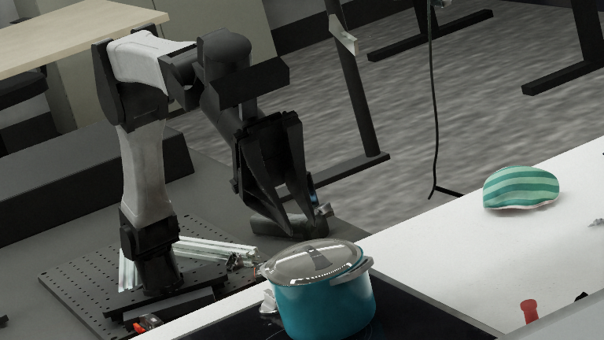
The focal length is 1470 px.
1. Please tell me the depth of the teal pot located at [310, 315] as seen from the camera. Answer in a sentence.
Seen from the camera, the teal pot located at [310, 315] lies at a depth of 5.4 ft.
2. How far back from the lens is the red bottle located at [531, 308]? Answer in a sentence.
The estimated depth of the red bottle located at [531, 308] from the camera is 4.5 ft.
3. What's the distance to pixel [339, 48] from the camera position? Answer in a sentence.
In this image, the depth of pixel [339, 48] is roughly 8.7 ft.
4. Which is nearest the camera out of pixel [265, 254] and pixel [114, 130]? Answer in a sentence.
The nearer to the camera, of pixel [265, 254] and pixel [114, 130], is pixel [265, 254].
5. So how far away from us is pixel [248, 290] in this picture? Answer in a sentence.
From the viewpoint of this photo, pixel [248, 290] is 6.2 ft away.
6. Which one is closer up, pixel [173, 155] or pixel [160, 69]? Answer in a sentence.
For pixel [173, 155] versus pixel [160, 69], closer to the camera is pixel [160, 69].
